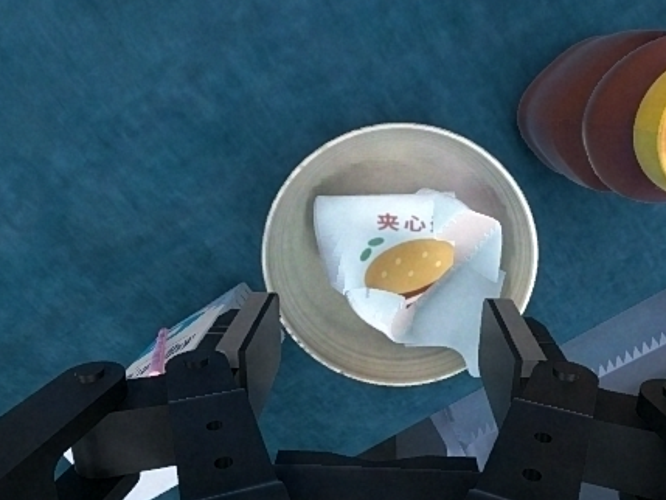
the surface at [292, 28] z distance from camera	0.274m
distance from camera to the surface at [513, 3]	0.262m
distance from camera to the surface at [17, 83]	0.294m
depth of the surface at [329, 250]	0.264m
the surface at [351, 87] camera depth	0.279m
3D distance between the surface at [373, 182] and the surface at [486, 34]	0.085m
